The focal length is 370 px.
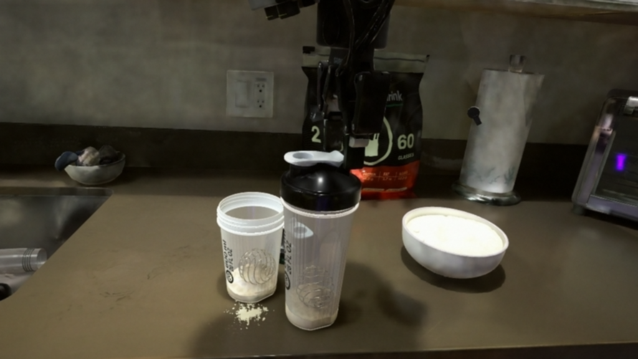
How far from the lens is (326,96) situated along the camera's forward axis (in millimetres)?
421

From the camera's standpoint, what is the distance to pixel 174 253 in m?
0.617

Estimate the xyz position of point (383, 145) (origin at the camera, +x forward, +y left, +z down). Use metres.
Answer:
(0.813, -0.140, -0.074)

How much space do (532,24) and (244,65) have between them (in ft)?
2.439

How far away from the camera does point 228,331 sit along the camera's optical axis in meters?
0.466

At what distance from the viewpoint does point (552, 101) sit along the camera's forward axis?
3.442 feet

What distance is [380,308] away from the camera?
525mm

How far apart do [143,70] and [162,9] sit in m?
0.148

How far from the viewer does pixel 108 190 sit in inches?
33.02

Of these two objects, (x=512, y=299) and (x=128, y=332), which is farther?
(x=512, y=299)

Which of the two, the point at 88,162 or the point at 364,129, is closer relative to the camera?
the point at 364,129

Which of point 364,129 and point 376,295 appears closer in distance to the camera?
point 364,129

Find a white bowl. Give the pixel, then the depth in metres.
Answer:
[476, 268], 0.551 metres

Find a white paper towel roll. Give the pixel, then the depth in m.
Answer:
[505, 98], 0.825 m

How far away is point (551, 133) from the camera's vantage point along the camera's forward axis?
1.084 metres

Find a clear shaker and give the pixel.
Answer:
[325,267]

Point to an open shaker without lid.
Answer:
[252,260]

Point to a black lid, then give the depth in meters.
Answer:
[304,184], 0.406 meters

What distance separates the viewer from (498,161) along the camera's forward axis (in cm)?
87.1

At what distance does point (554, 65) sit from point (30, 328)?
1231 mm

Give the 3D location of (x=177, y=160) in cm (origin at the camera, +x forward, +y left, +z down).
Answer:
(97.8, 36.8, -5.0)

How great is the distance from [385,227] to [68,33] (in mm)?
832

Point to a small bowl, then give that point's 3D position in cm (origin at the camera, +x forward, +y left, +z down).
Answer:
(80, 173), at (81.2, 51.8, -1.3)
